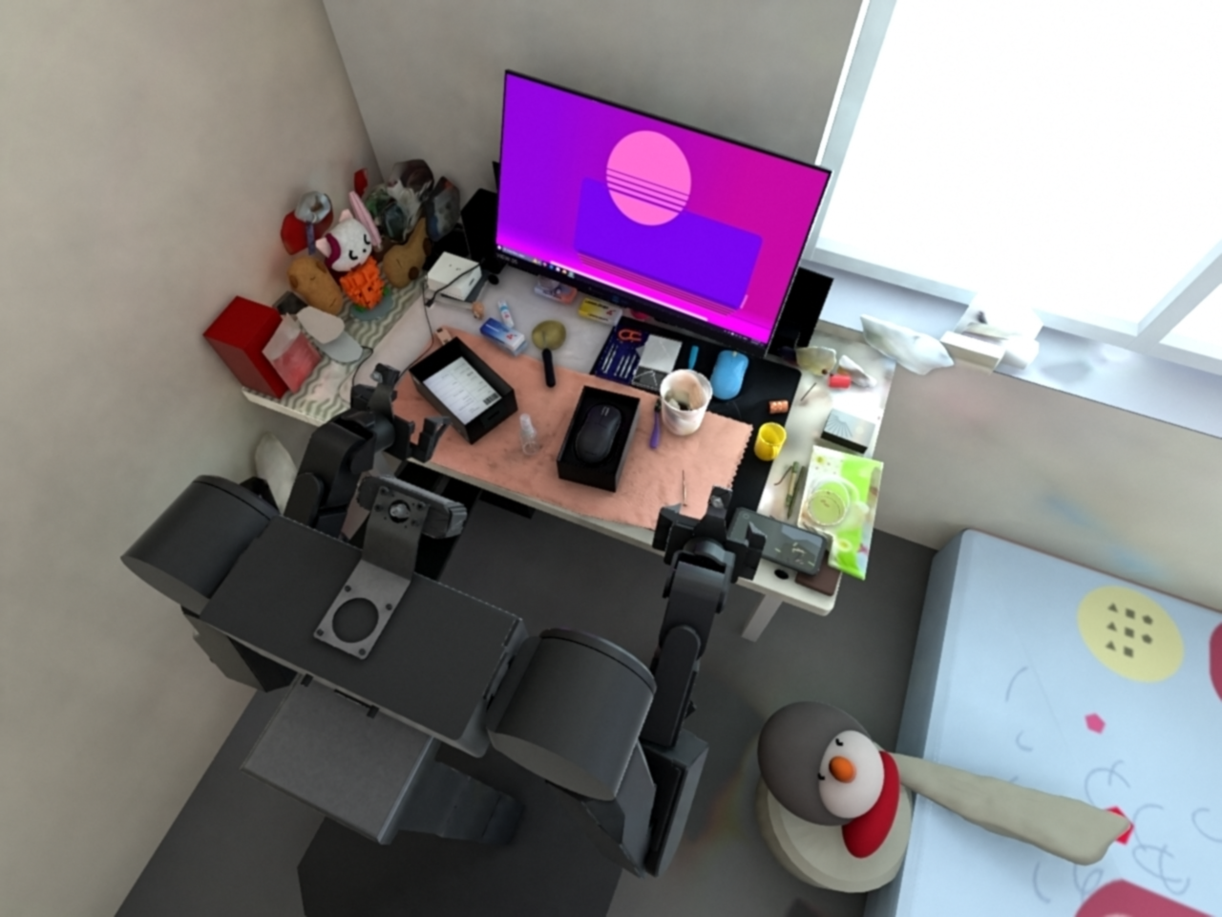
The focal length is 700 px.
Query: How long is the frosted plastic cup near (691, 399) in metres?
Result: I'd put the frosted plastic cup near (691, 399) at 0.12 m.
Query: What's the frosted plastic cup near (691, 399)'s width in metres?
Result: 0.09 m, roughly.
